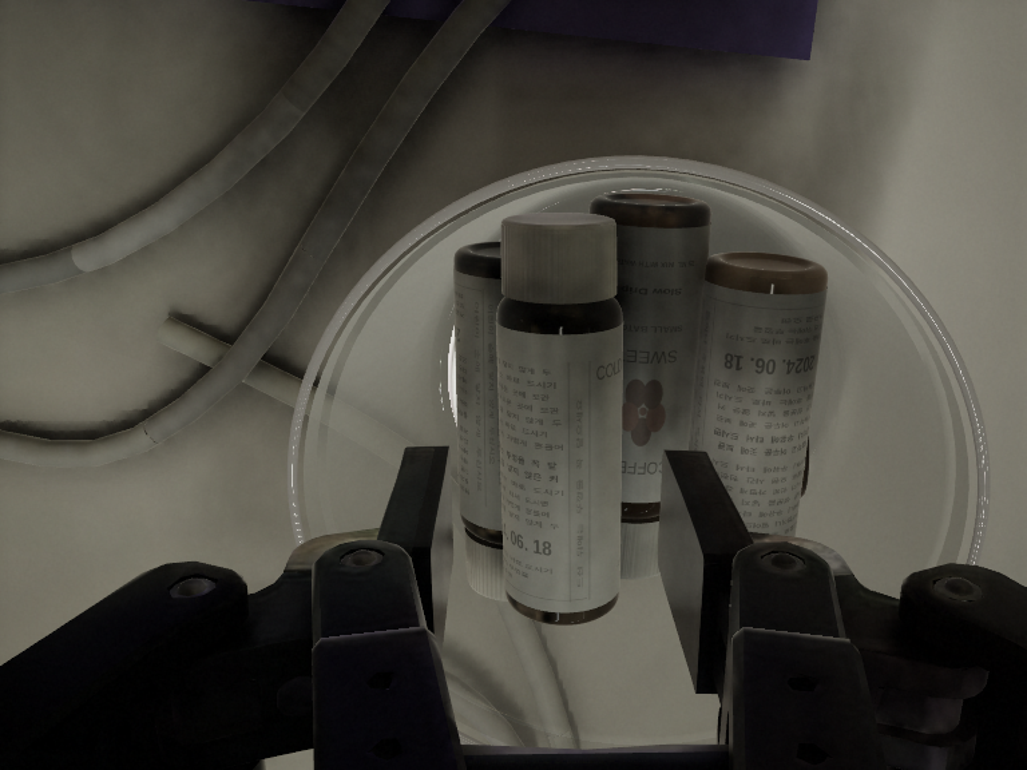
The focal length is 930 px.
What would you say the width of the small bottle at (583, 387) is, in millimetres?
23 mm

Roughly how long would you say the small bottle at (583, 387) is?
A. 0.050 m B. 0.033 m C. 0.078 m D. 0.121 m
C. 0.078 m

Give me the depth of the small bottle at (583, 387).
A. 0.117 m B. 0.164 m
B. 0.164 m

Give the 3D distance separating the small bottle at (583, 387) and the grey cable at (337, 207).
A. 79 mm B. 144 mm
A. 79 mm

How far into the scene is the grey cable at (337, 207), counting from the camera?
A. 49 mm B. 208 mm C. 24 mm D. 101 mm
B. 208 mm

